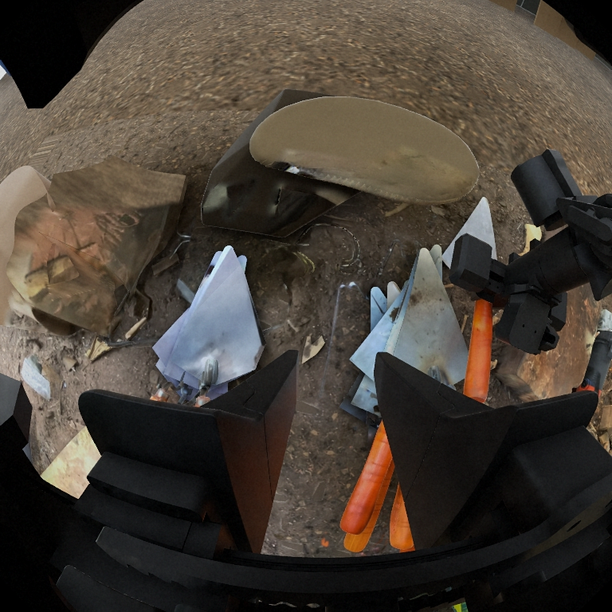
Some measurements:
<question>Judging by depth only, is the irregular brown slab located at 96,227 nearer to the viewer than point 409,378?</question>
<answer>No.</answer>
<question>Judging by depth only, is the orange handled steel trowel located at 474,367 nearer to the viewer than point 73,338?</question>
<answer>Yes.</answer>
<question>Judging by depth only, is point 277,237 nearer to the viewer than point 293,373?</question>
<answer>No.</answer>
<question>Judging by depth only, is point 228,112 nearer to the viewer than point 472,157?</question>
<answer>No.</answer>
<question>How far into the scene is point 525,320, counting from the camera? Report lengths in inches. Use a full sentence.</question>
<answer>Point 525,320 lies at roughly 9.1 in from the camera.</answer>
